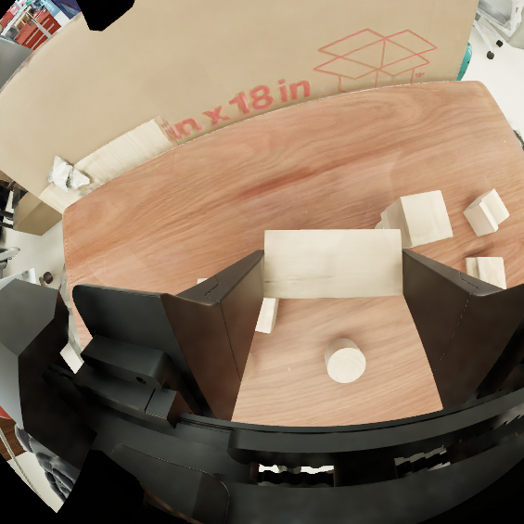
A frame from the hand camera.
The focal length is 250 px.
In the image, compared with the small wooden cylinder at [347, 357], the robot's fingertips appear higher.
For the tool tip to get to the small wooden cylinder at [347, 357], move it 2.1 centimeters right, 8.9 centimeters down and 1.7 centimeters forward.
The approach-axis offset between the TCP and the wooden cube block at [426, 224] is 2.6 centimeters.
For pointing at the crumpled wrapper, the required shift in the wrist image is up.
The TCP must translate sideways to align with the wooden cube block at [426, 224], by 5.8 centimeters right.
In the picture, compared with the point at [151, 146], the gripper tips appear lower.
